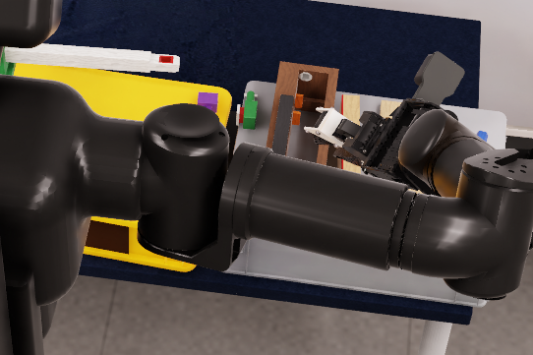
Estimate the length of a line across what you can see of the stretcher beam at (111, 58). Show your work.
Actual size ≈ 24.5 cm
Endpoints: (5, 51), (179, 64)
Size in the image = √((179 − 5)² + (64 − 51)²) = 174 px
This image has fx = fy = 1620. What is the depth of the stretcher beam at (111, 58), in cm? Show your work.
Depth = focal length × actual size ÷ size in the image = 1620 × 24.5 ÷ 174 = 228.1 cm
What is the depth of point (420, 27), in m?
2.718
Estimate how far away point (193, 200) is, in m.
1.570
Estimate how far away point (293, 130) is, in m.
2.411
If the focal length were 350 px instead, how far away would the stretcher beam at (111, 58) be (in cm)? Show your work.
Depth = focal length × actual size ÷ size in the image = 350 × 24.5 ÷ 174 = 49.3 cm
